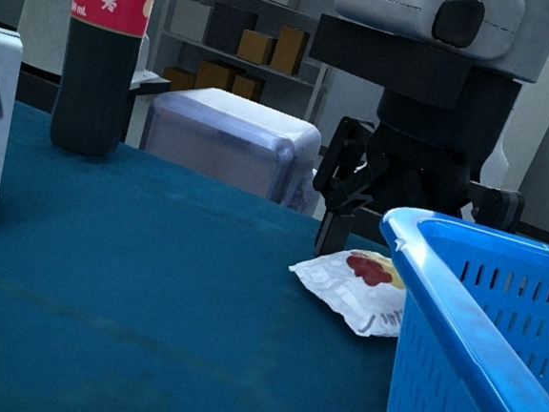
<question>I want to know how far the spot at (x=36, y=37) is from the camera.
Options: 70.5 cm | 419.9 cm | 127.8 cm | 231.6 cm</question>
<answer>70.5 cm</answer>
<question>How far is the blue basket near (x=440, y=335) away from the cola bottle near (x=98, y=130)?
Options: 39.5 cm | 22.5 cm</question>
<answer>39.5 cm</answer>
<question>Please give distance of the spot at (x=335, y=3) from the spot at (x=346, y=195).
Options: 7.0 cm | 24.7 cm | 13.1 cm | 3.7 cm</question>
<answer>13.1 cm</answer>
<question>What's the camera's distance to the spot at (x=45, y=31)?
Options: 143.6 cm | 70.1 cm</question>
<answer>70.1 cm</answer>
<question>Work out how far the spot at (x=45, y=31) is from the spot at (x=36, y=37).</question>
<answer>1.4 cm</answer>
